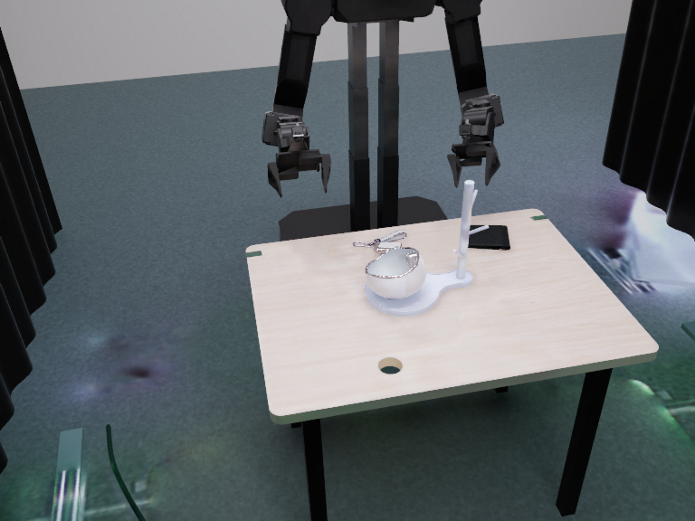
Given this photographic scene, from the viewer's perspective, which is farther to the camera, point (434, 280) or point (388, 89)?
point (388, 89)

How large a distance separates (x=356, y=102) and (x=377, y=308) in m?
0.763

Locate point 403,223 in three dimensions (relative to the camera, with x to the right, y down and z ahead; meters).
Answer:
(0.201, -0.132, 2.475)

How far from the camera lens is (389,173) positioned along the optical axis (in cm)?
217.1

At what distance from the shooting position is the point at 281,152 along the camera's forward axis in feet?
5.183

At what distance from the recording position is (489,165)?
164.3 cm

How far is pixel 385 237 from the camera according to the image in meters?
1.747

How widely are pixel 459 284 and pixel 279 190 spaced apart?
463 mm

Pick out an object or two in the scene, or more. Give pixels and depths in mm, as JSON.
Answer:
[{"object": "white bowl", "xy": [394, 278], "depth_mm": 1455}, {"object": "key fob keychain", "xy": [385, 243], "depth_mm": 1717}, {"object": "pale blue-grey stand", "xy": [423, 300], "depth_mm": 1524}]

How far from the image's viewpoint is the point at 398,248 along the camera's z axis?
155.3 cm

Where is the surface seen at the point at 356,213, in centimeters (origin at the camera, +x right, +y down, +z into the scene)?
(2.8, -15.4, 222.8)

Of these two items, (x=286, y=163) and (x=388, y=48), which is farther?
(x=388, y=48)

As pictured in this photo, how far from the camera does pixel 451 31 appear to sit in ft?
6.078

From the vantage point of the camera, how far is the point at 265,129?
182.9 cm

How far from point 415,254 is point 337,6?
0.700 metres

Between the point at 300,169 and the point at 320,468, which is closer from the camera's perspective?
the point at 320,468

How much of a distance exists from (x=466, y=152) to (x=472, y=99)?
305 millimetres

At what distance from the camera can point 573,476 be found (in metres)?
1.661
